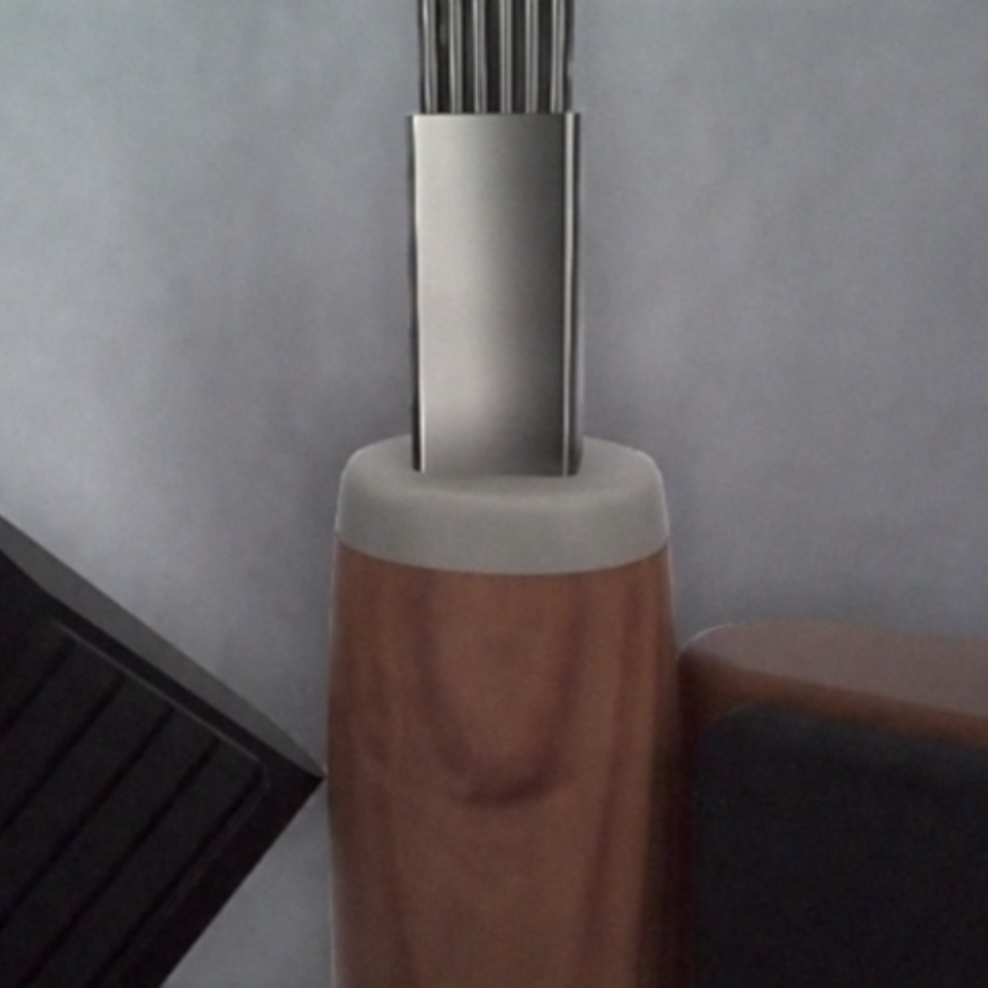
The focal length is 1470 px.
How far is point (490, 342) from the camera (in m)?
0.08
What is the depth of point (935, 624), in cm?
11.8
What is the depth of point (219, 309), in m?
0.11
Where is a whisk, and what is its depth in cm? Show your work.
Pixel: (507, 857)
Opposite edges: (340, 493), (664, 493)
Size in pixels = 664 - 340 = 324 px
Physical size ≈ 1.8 cm
Distance from the camera = focal length · physical size / size in pixels = 1470 · 1.8 / 324 = 8.2 cm
